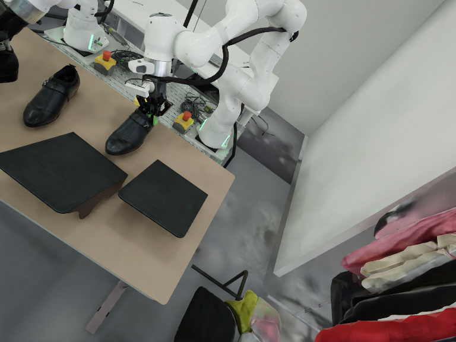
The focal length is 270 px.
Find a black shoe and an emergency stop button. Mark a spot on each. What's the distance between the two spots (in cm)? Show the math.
Black shoe: pixel (137, 126), depth: about 92.7 cm
Emergency stop button: pixel (101, 66), depth: about 131.9 cm
Difference in the image plane: about 47.1 cm
Depth difference = 131.9 - 92.7 = 39.2 cm
Total distance = sqrt(difference in the image plane^2 + depth difference^2) = sqrt(47.1^2 + 39.2^2) = 61.3 cm
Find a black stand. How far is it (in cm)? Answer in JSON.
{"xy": [66, 183], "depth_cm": 67.2}
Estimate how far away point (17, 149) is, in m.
0.661
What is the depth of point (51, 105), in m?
0.857
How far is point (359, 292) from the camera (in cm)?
135.1
